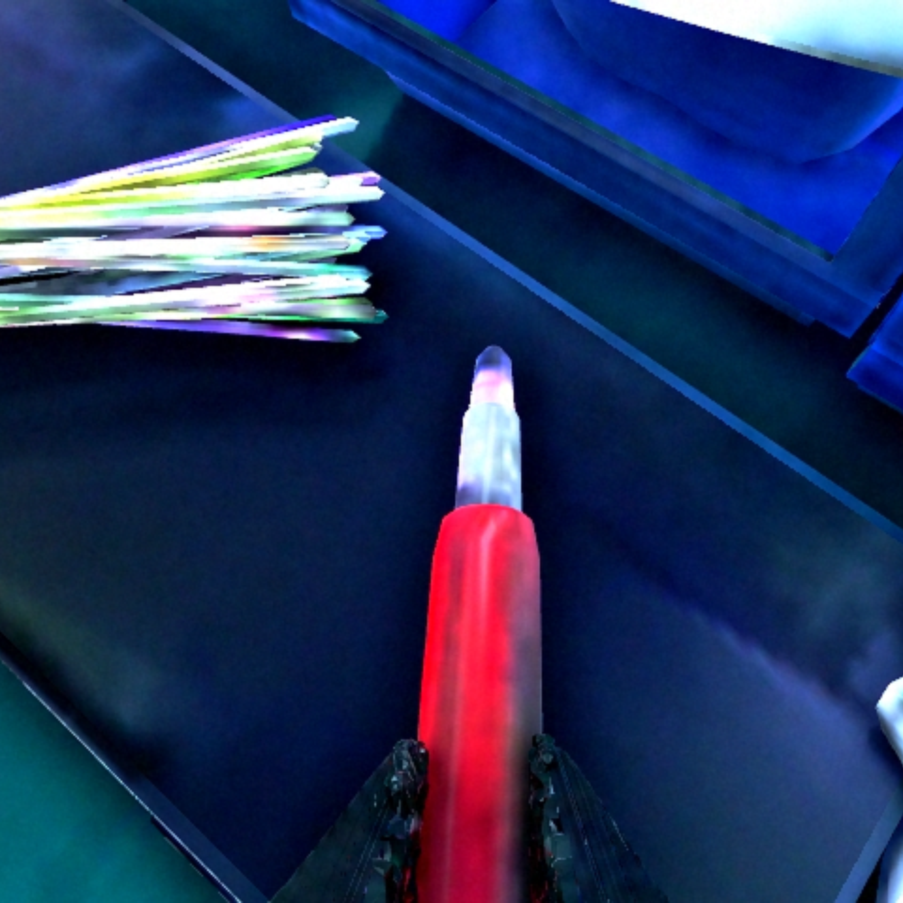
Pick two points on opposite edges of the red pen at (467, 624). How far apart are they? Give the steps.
Physical span ≈ 1.5 cm
Edge pixels: (427, 624), (539, 625)
Span in pixels = sqrt((539 - 427)^2 + (625 - 624)^2) = 112 px
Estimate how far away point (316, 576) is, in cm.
11.0
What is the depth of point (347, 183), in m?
0.117
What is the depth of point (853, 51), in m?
0.090
